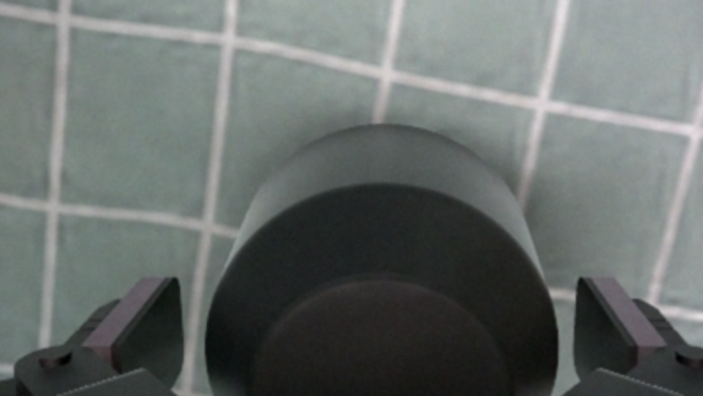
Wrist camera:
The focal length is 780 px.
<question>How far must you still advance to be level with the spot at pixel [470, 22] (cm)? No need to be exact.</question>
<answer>3 cm.</answer>
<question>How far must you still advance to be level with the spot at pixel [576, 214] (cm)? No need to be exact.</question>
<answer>3 cm.</answer>
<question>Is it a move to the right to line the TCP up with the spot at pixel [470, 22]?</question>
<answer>Yes.</answer>
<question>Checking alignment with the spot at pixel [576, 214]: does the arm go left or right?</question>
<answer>Right.</answer>
